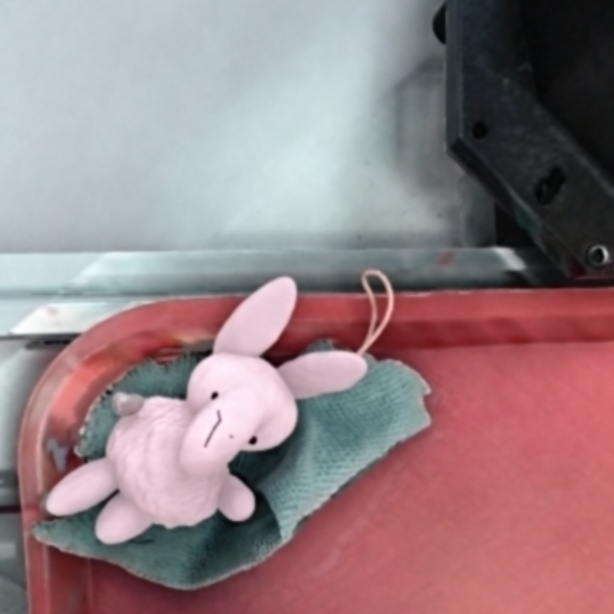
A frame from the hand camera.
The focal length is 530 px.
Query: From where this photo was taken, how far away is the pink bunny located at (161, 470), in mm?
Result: 147 mm.
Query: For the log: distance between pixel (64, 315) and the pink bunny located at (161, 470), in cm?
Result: 7.1 cm.
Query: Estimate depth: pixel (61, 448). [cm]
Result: 16.8 cm.
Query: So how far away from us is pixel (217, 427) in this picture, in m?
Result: 0.139 m.
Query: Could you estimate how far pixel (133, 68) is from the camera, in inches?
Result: 8.8 in.
